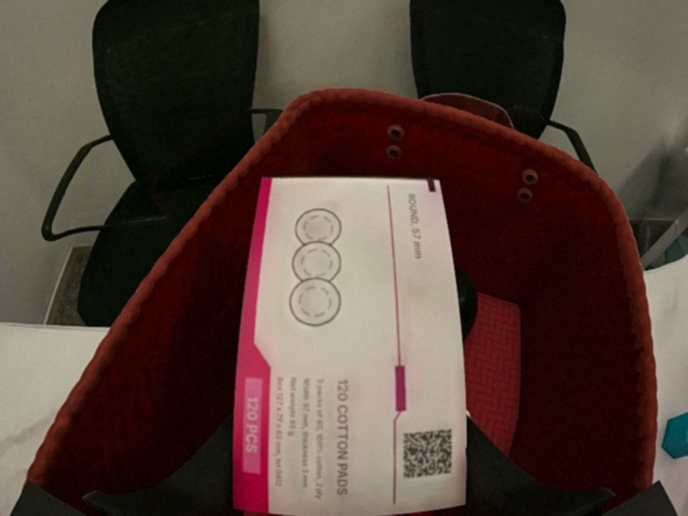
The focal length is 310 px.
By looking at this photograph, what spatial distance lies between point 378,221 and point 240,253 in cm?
10.0

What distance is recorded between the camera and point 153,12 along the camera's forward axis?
46.0 centimetres

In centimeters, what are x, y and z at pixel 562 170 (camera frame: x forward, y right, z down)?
(20.2, 17.4, -7.0)

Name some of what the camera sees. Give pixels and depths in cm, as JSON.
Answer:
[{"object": "white paper box", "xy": [370, 340], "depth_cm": 10.0}]

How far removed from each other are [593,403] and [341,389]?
6.55 inches

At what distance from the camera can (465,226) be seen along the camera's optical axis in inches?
10.64

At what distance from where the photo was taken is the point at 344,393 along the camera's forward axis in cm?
9.3

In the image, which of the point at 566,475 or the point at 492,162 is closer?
the point at 566,475

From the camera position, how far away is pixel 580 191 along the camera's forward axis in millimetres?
197

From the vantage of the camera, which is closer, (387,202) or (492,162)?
(387,202)

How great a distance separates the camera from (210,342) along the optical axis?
17.2cm

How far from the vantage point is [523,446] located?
193mm

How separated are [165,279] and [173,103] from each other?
2.177ft

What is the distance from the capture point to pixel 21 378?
214mm

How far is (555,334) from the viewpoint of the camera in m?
0.21

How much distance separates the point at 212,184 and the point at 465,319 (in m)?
0.80

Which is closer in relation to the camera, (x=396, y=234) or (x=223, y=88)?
(x=396, y=234)

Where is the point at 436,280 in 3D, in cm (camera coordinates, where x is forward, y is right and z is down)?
(11.0, 3.3, 0.8)
